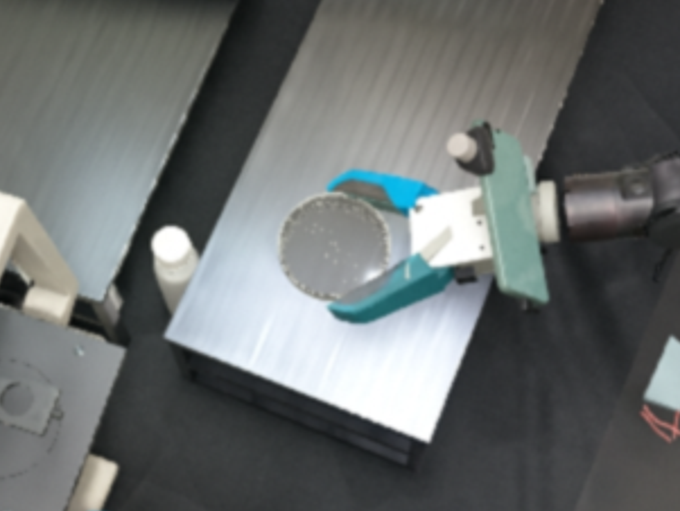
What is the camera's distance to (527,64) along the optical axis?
1378mm

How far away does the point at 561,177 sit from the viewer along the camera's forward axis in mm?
1500

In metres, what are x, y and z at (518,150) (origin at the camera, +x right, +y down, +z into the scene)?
(0.150, -0.089, 1.190)

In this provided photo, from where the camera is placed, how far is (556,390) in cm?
141.8

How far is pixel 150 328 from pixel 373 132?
0.315m

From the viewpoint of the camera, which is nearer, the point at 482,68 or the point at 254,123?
the point at 482,68

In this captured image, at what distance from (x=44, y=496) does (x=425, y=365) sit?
14.28 inches

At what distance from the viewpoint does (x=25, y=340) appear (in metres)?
1.238

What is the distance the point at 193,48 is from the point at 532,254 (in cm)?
42.4

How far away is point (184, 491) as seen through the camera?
138.1cm

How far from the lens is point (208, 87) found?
1538 millimetres

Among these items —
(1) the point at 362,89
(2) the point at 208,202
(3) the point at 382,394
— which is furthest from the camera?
(2) the point at 208,202

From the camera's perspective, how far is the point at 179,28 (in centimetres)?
137.5

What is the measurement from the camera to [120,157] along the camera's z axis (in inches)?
52.23

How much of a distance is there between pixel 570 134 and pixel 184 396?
50.0cm

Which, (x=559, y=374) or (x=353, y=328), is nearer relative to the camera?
(x=353, y=328)

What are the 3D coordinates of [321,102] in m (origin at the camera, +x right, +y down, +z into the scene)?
(-0.018, -0.150, 1.364)
